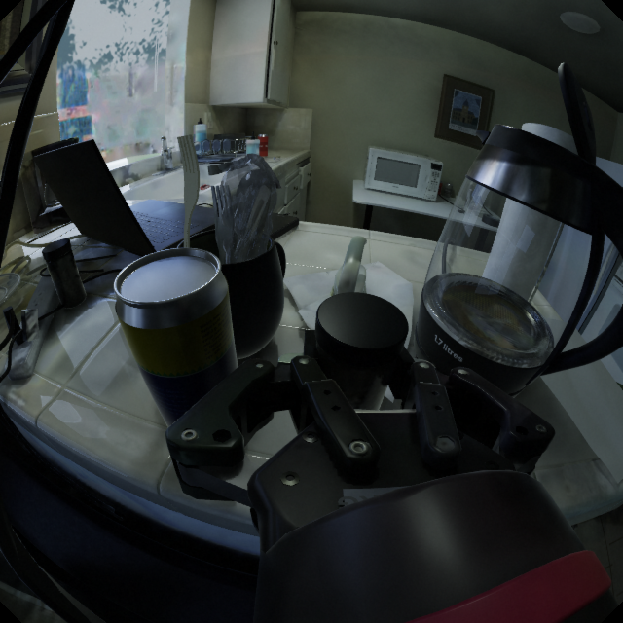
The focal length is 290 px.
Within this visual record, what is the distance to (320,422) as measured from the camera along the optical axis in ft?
0.28

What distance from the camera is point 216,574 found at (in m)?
0.32

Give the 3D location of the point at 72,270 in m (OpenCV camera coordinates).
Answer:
(-0.323, -0.056, 0.302)

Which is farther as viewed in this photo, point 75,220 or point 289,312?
point 75,220

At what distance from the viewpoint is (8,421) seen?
0.18m

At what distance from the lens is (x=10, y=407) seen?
18.0 cm

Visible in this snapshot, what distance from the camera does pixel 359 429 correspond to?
0.258 ft

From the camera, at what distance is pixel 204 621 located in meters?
0.24

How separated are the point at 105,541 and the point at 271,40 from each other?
88.33 inches

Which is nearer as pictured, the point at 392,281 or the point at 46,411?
the point at 46,411

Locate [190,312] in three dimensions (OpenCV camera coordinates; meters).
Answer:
(-0.049, 0.001, 0.112)

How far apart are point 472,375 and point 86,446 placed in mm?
277

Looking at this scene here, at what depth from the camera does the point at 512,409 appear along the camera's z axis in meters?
0.09

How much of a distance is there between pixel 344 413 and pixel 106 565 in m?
0.57

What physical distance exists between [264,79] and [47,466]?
1.95 metres

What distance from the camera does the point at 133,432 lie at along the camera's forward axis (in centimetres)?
19.8

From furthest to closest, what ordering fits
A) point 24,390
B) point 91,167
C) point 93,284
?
point 93,284 → point 91,167 → point 24,390
